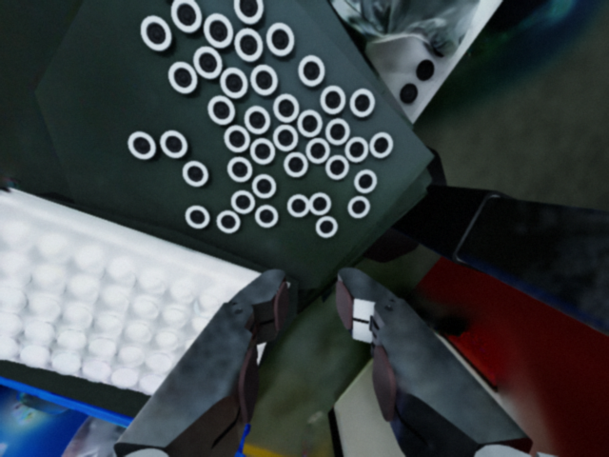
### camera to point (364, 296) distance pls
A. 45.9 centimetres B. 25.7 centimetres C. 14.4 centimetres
C

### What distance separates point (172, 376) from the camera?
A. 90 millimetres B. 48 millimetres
A

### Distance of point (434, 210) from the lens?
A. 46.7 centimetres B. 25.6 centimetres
A

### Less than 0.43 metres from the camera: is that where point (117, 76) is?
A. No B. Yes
B

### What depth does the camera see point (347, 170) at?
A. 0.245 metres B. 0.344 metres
A

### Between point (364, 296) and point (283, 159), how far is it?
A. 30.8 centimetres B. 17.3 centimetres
B

